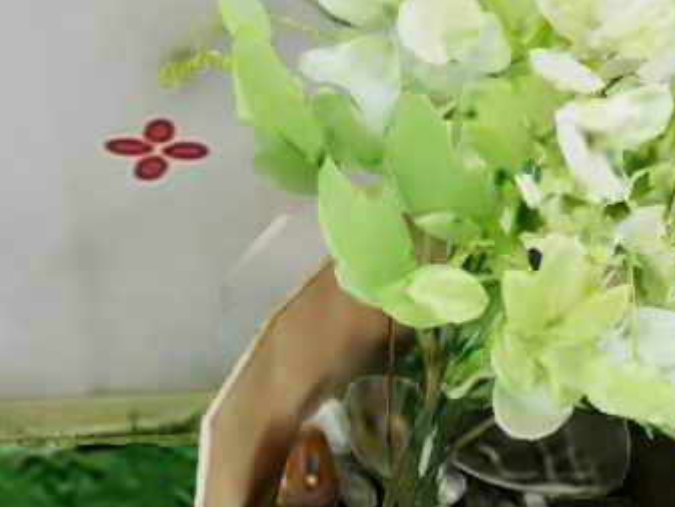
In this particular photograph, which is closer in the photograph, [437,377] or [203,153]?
[437,377]

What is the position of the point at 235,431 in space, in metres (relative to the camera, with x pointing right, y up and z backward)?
(-0.032, -0.057, -0.751)

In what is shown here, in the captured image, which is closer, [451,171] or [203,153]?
[451,171]

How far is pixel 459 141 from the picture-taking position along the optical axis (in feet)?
2.166

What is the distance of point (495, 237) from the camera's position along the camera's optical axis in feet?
2.066

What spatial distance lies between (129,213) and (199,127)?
2.20 inches

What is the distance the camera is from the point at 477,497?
0.780 m

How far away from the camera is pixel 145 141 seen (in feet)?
2.702

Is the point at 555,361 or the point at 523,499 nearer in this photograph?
the point at 555,361

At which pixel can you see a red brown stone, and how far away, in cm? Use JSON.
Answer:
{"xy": [321, 483], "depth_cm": 77.5}

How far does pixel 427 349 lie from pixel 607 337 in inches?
2.36

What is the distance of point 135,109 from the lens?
80.9 centimetres

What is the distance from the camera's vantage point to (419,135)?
638 millimetres

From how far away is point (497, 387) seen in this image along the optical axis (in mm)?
650

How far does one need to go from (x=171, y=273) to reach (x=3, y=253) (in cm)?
6.2

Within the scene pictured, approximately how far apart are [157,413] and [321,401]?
0.499 ft

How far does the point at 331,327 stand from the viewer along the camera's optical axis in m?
0.784

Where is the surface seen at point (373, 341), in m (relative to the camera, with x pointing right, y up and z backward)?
(0.012, -0.030, -0.815)
